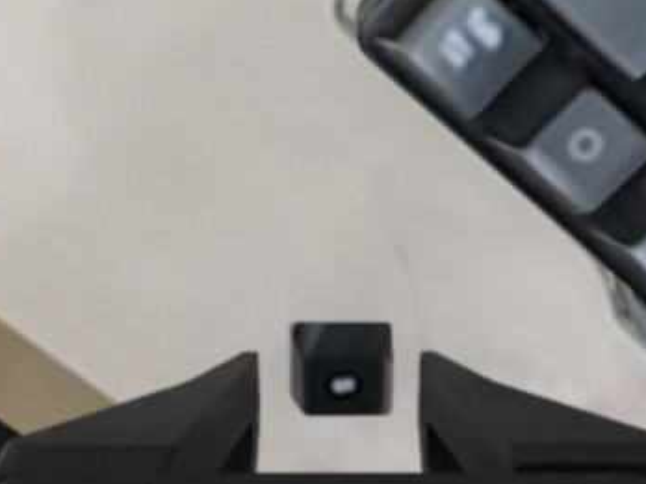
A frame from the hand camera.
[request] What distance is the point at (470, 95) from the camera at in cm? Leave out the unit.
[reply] 15.0
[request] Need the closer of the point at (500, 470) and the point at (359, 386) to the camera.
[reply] point at (500, 470)
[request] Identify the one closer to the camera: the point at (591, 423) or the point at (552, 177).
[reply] point at (591, 423)
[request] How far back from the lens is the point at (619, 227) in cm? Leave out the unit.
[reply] 16.1
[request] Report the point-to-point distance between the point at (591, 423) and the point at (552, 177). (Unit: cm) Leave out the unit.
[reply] 4.7
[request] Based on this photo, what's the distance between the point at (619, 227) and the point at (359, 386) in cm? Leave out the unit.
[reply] 5.4
